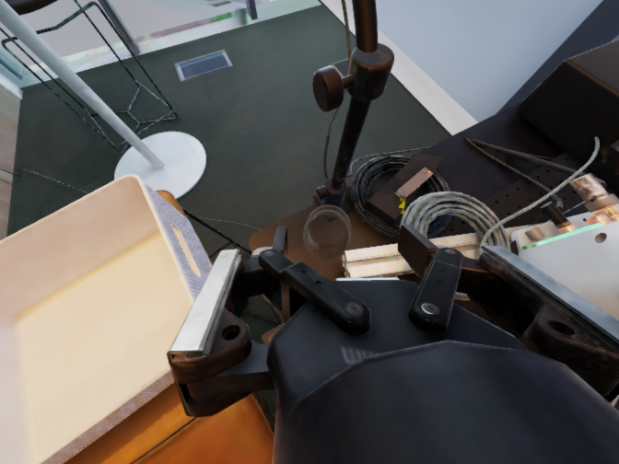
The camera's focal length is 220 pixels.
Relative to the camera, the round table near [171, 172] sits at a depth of 1.34 m.
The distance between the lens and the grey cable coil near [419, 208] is 0.29 m.
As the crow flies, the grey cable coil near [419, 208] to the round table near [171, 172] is 1.52 m.
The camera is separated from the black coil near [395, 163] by 0.40 m.
